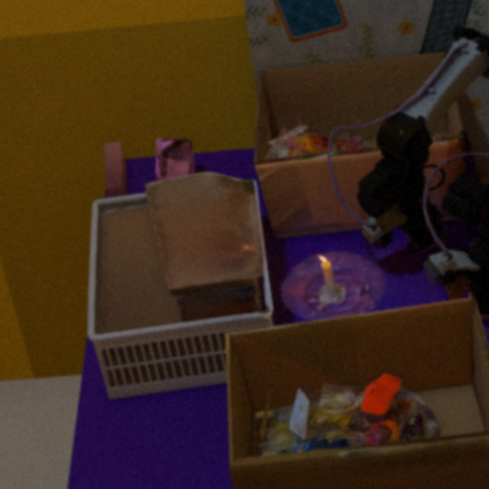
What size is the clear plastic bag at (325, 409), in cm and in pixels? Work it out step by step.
Physical size ≈ 9.7 cm
Opposite edges: (294, 406), (355, 412)
Size in the image = √((355 − 294)² + (412 − 406)²) = 61 px
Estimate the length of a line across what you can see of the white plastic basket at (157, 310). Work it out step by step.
Physical size ≈ 30.4 cm
Opposite edges: (88, 294), (267, 271)
Size in the image = √((267 − 88)² + (294 − 271)²) = 180 px
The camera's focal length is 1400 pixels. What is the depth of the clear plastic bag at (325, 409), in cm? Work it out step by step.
Depth = focal length × physical size ÷ size in the image = 1400 × 9.7 ÷ 61 = 222.6 cm
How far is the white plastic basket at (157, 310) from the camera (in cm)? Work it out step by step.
Depth = focal length × physical size ÷ size in the image = 1400 × 30.4 ÷ 180 = 236.4 cm
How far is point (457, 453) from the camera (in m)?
1.958
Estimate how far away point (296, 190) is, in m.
2.616
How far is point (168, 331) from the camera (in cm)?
228.1
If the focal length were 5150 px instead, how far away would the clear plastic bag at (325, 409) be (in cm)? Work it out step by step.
Depth = focal length × physical size ÷ size in the image = 5150 × 9.7 ÷ 61 = 818.9 cm
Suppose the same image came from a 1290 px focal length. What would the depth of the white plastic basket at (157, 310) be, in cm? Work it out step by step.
Depth = focal length × physical size ÷ size in the image = 1290 × 30.4 ÷ 180 = 217.9 cm
